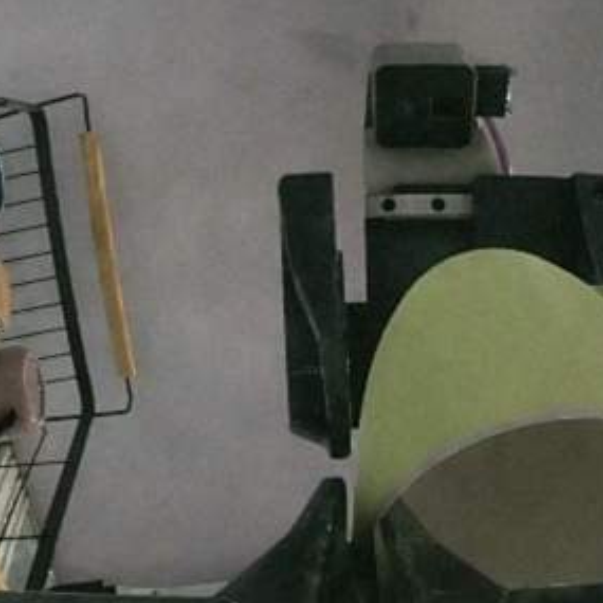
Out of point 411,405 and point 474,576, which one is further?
point 411,405

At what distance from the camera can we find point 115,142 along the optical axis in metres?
0.682

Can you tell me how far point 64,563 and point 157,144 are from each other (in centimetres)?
57.9

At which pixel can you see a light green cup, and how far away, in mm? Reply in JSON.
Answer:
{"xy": [587, 460], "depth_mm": 178}

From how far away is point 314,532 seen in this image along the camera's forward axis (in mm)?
102

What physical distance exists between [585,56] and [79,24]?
0.572 m

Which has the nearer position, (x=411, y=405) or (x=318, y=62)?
(x=411, y=405)

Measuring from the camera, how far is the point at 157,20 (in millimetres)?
647

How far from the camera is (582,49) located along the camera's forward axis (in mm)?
717

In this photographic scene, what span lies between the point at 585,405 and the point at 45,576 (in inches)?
15.50

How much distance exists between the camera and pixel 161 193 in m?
0.708

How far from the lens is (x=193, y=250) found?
734 millimetres

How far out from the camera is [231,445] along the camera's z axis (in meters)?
0.820

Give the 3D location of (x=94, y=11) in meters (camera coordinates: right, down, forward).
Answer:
(-0.218, -0.311, 0.632)

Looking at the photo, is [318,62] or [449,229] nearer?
[449,229]

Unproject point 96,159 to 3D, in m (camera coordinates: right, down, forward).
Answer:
(-0.192, -0.138, 0.596)

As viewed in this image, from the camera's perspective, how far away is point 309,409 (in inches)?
9.73

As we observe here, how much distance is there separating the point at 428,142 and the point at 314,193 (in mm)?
61
